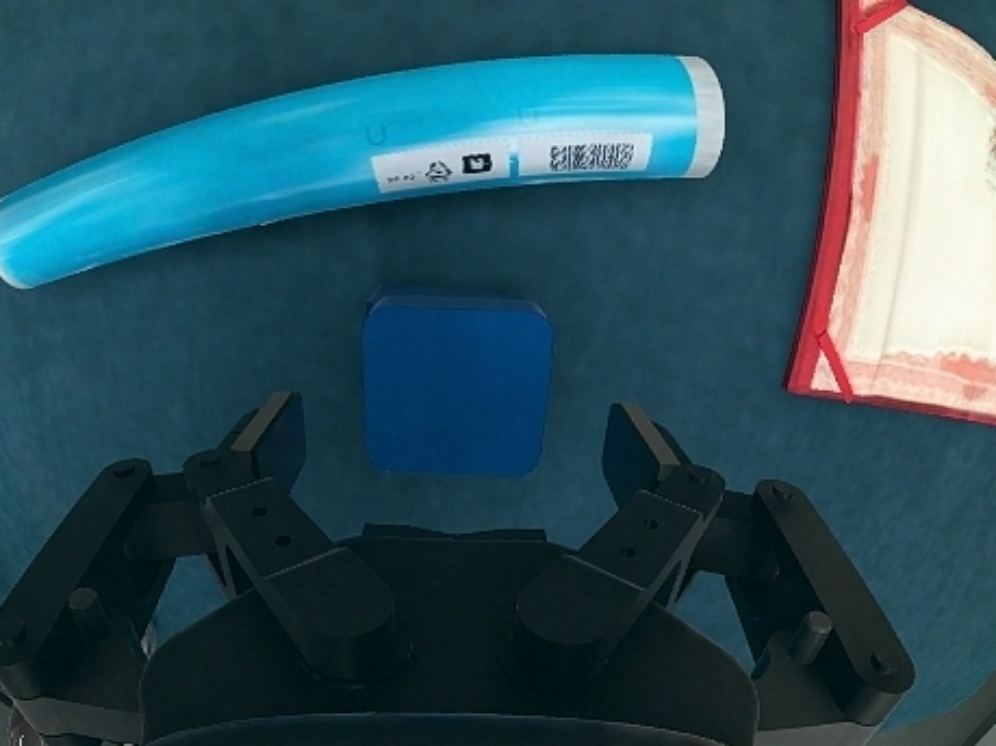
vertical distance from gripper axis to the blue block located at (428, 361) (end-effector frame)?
Nudge it 0.3 inches up.

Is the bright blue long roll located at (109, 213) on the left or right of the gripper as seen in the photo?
Confirmed: left.

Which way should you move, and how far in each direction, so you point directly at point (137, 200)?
4.6 inches left and 2.7 inches up in the gripper frame.

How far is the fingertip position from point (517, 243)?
3.9 inches in a straight line.

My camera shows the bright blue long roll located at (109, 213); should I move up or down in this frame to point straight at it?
Up in the wrist-cam view.

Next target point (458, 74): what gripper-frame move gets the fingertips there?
0.0 inches right, 4.1 inches up and 1.8 inches forward, gripper frame.

